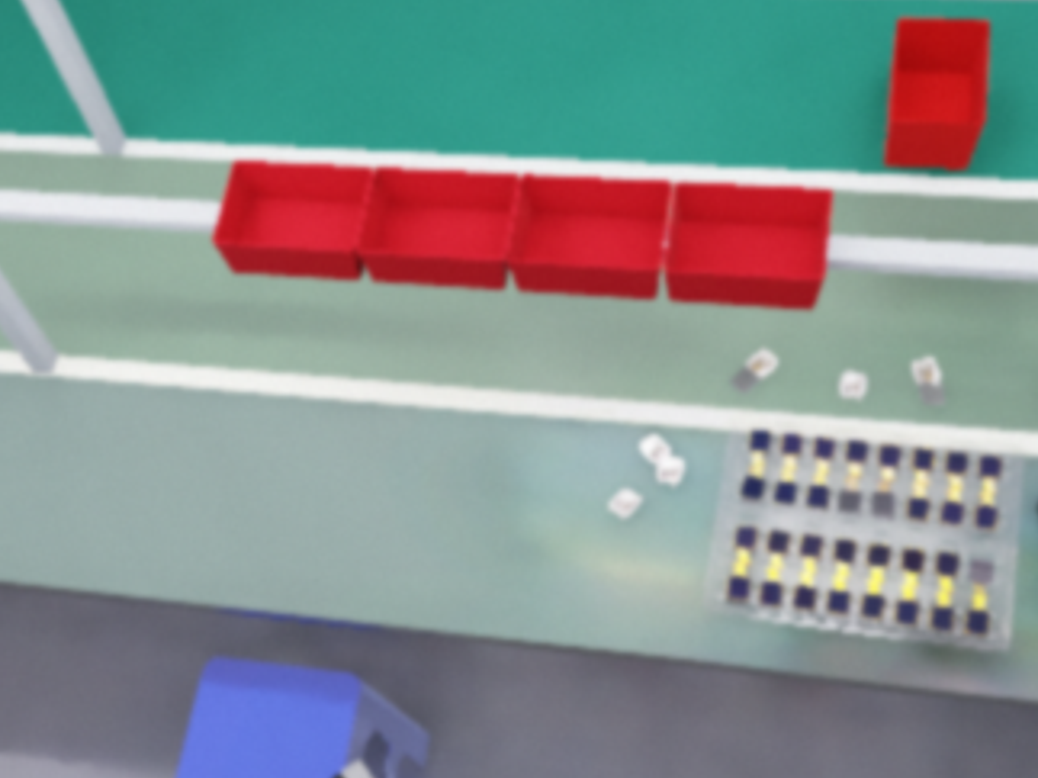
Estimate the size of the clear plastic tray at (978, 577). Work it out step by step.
Physical span ≈ 44.8 cm
Edge pixels: (716, 517), (1018, 551)
Apparent span = √((1018 − 716)² + (551 − 517)²) = 304 px
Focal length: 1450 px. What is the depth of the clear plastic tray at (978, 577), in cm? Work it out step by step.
Distance = focal length × physical span / apparent span = 1450 × 44.8 / 304 = 213.7 cm
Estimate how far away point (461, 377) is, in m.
2.451
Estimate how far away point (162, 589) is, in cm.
237.5
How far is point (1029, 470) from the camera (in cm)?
223.5
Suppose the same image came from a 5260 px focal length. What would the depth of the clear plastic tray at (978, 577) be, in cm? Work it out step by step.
Distance = focal length × physical span / apparent span = 5260 × 44.8 / 304 = 775.2 cm
